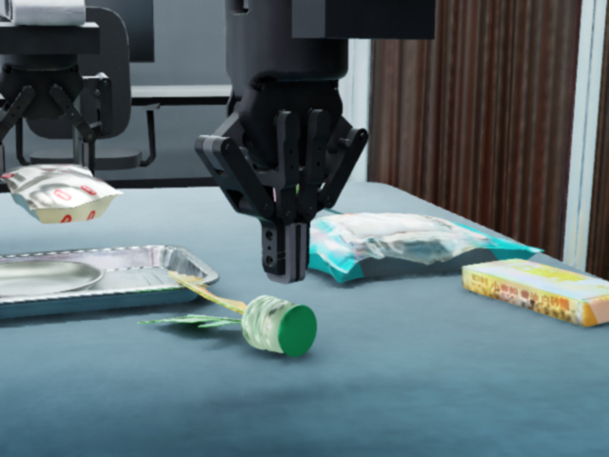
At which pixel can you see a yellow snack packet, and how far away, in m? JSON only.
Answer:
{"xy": [530, 291], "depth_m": 0.805}

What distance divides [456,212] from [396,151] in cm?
17.5

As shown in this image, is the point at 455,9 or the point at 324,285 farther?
the point at 455,9

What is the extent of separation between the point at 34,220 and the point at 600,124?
0.701 meters

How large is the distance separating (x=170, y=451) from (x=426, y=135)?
100.1 centimetres

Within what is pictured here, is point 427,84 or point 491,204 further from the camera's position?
point 427,84

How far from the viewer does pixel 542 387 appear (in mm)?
622

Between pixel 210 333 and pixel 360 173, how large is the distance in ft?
2.923

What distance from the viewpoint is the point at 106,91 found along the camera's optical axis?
38.60 inches

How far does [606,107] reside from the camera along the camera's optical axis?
3.601 feet

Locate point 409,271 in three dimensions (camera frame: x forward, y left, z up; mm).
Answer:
(934, -101, -42)

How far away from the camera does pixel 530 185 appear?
4.166ft

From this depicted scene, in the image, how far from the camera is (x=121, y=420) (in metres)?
0.568

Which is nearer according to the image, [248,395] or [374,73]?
[248,395]

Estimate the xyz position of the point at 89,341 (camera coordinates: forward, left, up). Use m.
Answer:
(0.721, 0.159, -0.084)

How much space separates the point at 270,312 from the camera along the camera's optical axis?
0.679 metres

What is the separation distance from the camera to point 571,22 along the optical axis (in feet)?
3.939

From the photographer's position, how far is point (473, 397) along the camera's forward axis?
60.5 centimetres
